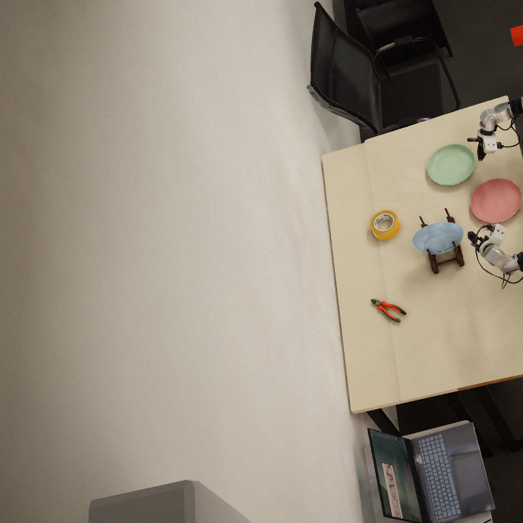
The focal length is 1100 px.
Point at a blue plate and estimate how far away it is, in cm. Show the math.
Position in the image: (436, 238)
Edge pixels: (412, 244), (463, 232)
Size in the image = √((463 − 412)² + (244 − 232)²) = 52 px
True size ≈ 19.1 cm
Distance from the camera = focal length × true size / size in the image = 1100 × 19.1 / 52 = 404.0 cm
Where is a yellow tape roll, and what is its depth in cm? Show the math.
Position in the image: (391, 230)
Edge pixels: (377, 212), (393, 237)
Size in the image = √((393 − 377)² + (237 − 212)²) = 30 px
True size ≈ 11.8 cm
Distance from the camera = focal length × true size / size in the image = 1100 × 11.8 / 30 = 432.7 cm
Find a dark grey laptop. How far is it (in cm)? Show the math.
Position in the image: (424, 486)
Edge pixels: (376, 481), (483, 461)
Size in the image = √((483 − 376)² + (481 − 461)²) = 109 px
True size ≈ 39.6 cm
Distance from the camera = focal length × true size / size in the image = 1100 × 39.6 / 109 = 399.6 cm
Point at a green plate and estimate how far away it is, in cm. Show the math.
Position in the image: (453, 165)
Edge pixels: (427, 164), (475, 164)
Size in the image = 475 − 427 = 48 px
True size ≈ 18.7 cm
Distance from the camera = focal length × true size / size in the image = 1100 × 18.7 / 48 = 428.5 cm
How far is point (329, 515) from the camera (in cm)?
346.0
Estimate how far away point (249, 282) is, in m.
3.265
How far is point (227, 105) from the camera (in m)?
3.524
